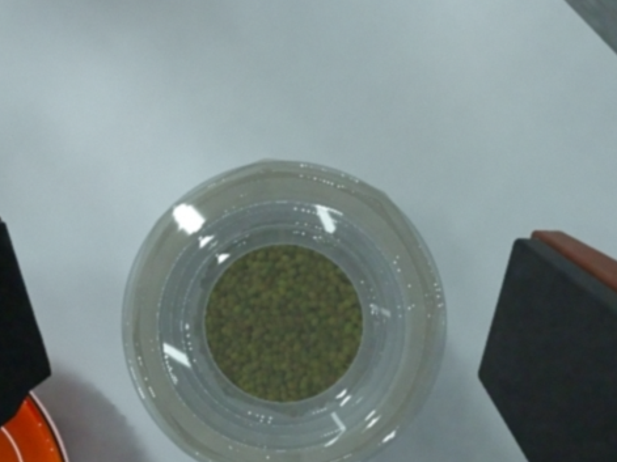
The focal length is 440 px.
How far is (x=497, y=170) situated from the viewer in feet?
0.97

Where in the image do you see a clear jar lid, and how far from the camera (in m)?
(273,354), 0.098 m

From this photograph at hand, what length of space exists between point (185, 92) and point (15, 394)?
0.866ft

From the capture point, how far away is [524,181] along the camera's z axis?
29.6 cm

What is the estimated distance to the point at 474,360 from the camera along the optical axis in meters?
0.27

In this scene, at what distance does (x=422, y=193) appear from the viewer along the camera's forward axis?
0.959 feet

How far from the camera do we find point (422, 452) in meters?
0.26

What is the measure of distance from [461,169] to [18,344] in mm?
277

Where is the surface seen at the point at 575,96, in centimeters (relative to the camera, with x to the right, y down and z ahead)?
(16.9, -7.9, 30.9)

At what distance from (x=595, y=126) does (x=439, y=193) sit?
4.28 inches

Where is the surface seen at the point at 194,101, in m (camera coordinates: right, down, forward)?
(-0.074, -0.076, 0.298)

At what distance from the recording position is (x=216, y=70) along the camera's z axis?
0.30m

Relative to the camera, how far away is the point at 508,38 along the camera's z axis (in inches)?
12.37

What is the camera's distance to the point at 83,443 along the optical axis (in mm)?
253
